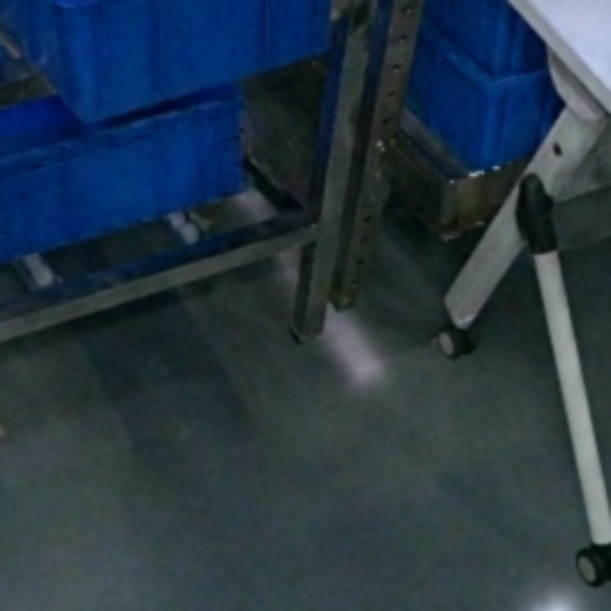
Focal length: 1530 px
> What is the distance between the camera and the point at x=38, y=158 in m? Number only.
2.08
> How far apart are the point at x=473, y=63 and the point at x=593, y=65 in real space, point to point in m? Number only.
0.37
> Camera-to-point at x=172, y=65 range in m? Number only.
1.71
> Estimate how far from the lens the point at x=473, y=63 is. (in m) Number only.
2.14
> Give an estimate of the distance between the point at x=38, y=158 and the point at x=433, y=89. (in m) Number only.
0.59
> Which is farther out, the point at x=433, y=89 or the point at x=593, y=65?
point at x=433, y=89
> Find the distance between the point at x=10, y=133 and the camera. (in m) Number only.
2.40
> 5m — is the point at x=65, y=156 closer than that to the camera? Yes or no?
Yes.
